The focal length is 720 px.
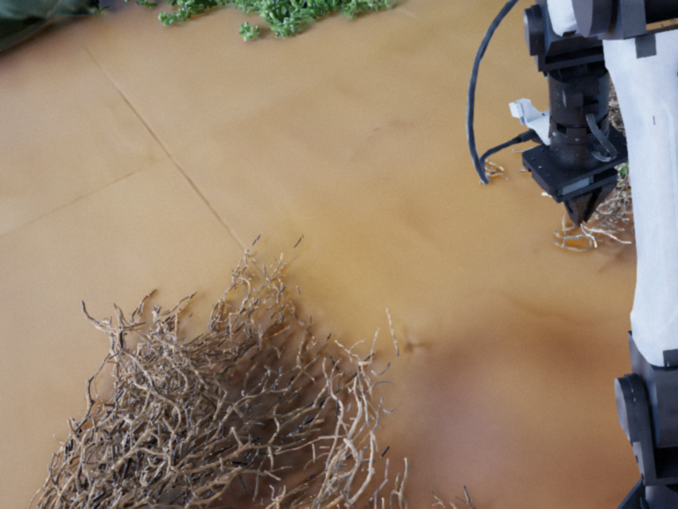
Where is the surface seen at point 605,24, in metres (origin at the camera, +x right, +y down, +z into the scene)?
(0.144, -0.124, 0.384)

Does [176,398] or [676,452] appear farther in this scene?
[176,398]

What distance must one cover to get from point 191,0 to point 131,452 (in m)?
1.30

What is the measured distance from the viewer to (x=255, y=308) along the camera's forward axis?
3.027ft

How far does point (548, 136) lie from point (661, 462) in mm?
395

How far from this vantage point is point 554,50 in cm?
62.8

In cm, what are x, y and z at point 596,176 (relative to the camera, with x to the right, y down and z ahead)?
(26.6, -8.0, 73.5)

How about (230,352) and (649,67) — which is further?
(230,352)

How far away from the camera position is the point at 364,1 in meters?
1.56

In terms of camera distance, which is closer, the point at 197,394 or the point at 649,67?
the point at 649,67

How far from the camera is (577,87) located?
648 mm

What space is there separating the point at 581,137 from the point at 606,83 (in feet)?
0.19

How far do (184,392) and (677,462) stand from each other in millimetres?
498

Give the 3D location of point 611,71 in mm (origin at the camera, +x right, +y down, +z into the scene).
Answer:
(159, -107, 416)

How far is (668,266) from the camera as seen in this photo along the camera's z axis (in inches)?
16.19

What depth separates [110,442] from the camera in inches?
31.79

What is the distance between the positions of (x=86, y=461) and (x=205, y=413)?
131mm

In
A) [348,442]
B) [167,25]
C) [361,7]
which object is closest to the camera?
[348,442]

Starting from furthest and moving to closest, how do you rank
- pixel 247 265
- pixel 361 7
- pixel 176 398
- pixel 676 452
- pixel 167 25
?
pixel 167 25 > pixel 361 7 > pixel 247 265 > pixel 176 398 > pixel 676 452

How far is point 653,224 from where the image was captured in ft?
1.34

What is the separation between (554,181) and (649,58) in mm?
348

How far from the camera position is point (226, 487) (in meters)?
0.71

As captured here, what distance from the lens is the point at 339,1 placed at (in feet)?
5.32
